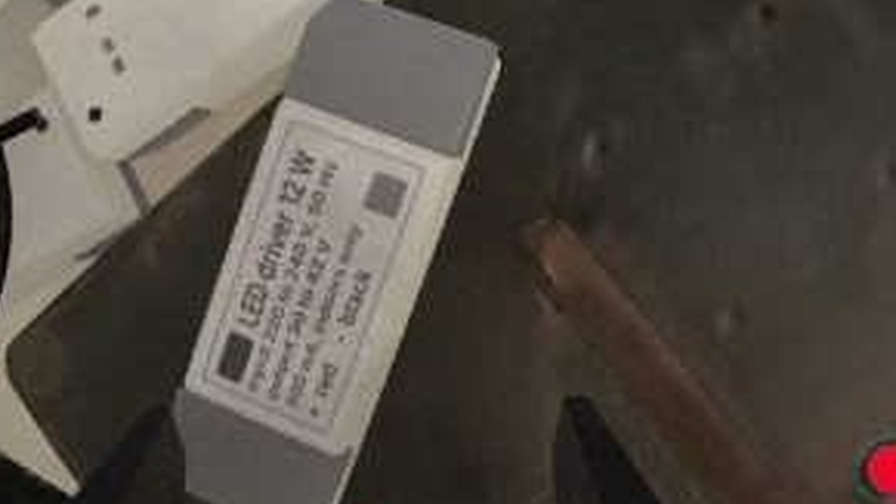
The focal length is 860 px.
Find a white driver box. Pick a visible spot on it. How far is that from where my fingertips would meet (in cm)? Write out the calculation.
Where the fingertips would meet: pixel (364, 429), depth: about 11.5 cm
White driver box: pixel (301, 313), depth: about 13.6 cm
Ahead = object depth - fingertip depth = 13.6 - 11.5 = 2.1 cm
Right of the fingertips: about -1.1 cm
Down from the fingertips: about -1.2 cm
Distance = sqrt(ahead^2 + right^2 + down^2) = sqrt(2.1^2 + (-1.1)^2 + (-1.2)^2) = 2.7 cm
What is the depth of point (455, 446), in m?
0.15
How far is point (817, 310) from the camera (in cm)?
14.3
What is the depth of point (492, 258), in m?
0.15
